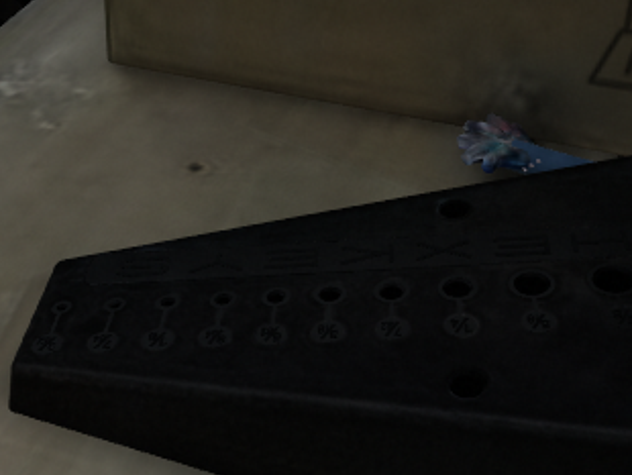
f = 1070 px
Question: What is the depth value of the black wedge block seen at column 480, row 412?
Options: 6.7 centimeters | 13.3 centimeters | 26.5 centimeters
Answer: 26.5 centimeters

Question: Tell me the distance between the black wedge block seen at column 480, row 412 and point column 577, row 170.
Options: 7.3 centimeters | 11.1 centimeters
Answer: 11.1 centimeters

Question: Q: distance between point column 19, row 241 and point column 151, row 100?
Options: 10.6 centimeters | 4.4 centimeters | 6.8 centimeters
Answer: 10.6 centimeters

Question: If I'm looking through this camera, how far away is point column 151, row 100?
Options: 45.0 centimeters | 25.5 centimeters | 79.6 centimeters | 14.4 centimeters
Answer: 45.0 centimeters

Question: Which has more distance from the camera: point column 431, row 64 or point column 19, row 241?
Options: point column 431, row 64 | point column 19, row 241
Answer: point column 431, row 64

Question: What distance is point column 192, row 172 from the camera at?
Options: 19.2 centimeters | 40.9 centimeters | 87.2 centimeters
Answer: 40.9 centimeters

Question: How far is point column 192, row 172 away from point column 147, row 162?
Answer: 1.9 centimeters

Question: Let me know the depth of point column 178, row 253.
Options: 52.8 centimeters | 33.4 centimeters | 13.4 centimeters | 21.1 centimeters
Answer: 33.4 centimeters

